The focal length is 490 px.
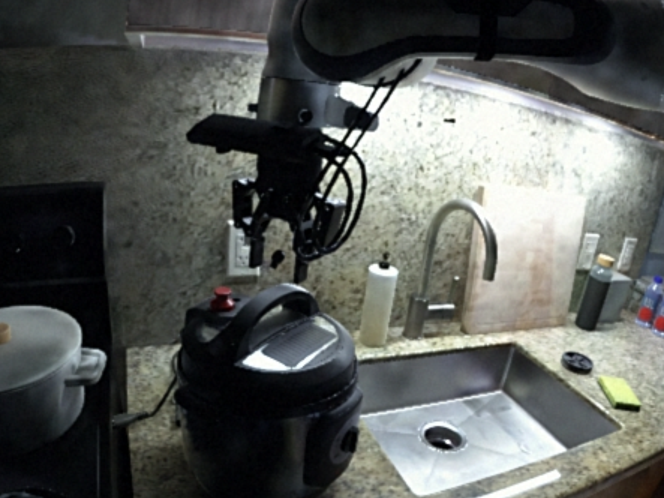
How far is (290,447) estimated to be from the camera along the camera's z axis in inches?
20.80

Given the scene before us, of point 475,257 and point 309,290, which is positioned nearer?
point 309,290

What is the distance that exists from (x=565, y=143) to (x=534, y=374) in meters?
0.615

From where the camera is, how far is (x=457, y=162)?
1082mm

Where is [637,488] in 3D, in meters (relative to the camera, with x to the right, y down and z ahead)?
(0.691, 0.529, 0.857)

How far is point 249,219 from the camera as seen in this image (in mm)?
586

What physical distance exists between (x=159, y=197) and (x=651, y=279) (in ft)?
5.195

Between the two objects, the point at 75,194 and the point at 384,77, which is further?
the point at 75,194

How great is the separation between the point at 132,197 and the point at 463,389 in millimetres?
888

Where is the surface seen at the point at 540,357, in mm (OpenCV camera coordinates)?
(508, 258, 1094)

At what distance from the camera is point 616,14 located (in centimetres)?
31.0

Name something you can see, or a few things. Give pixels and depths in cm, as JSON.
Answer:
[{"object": "pot lid", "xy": [3, 345], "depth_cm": 56.0}, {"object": "tap spout", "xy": [489, 230], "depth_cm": 89.0}, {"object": "grey pot", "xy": [41, 407], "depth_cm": 52.9}, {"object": "black cooker lid", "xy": [284, 320], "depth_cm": 62.0}]

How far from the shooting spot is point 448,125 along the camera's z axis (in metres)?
1.042

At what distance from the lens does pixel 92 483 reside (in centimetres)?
52.4

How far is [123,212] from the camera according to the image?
85.9cm

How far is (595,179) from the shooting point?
1.262 meters

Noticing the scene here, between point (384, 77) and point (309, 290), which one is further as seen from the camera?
point (309, 290)

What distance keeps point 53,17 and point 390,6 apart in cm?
69.3
